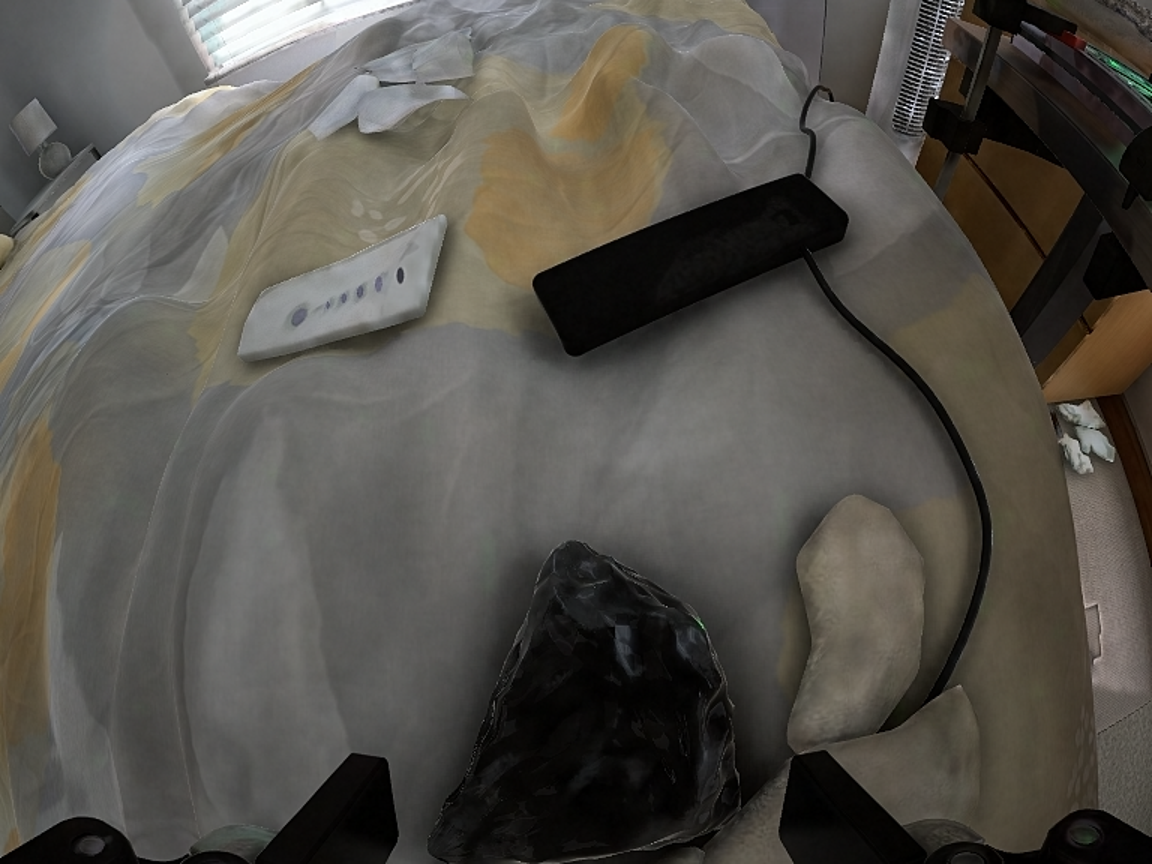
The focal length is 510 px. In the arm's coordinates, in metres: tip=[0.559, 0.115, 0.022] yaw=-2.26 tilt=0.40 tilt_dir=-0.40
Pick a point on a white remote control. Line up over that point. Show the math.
White remote control: at (285, 326)
Where the gripper would land: (601, 759)
Gap right in the picture ≈ -0.164 m
Gap up in the picture ≈ 0.180 m
Picture right, in the arm's axes = (cos(yaw), sin(yaw)) = (cos(-2.26), sin(-2.26)) = (-0.636, -0.772)
Picture up, in the arm's axes = (-sin(yaw), cos(yaw)) = (0.772, -0.636)
Move = gap right × picture right + gap up × picture up = -0.164 × (-0.636, -0.772) + 0.180 × (0.772, -0.636) = (0.243, 0.012) m
Goal = tip + move = (0.559, 0.115) + (0.243, 0.012) = (0.802, 0.127) m
Distance to move = √(0.243² + 0.012²) = 0.243 m
Already lined up (within 0.02 m)? 0.243 ≥ 0.02, so no
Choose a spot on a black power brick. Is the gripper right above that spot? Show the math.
Black power brick: at (722, 233)
Where the gripper would land: (601, 759)
Gap right in the picture ≈ 0.060 m
Gap up in the picture ≈ 0.212 m
Picture right, in the arm's axes = (cos(yaw), sin(yaw)) = (cos(-2.26), sin(-2.26)) = (-0.636, -0.772)
Picture up, in the arm's axes = (-sin(yaw), cos(yaw)) = (0.772, -0.636)
Move = gap right × picture right + gap up × picture up = 0.060 × (-0.636, -0.772) + 0.212 × (0.772, -0.636) = (0.126, -0.181) m
Goal = tip + move = (0.559, 0.115) + (0.126, -0.181) = (0.685, -0.066) m
Distance to move = √(0.126² + (-0.181)²) = 0.221 m
Lined up (within 0.02 m)? 0.221 ≥ 0.02, so no
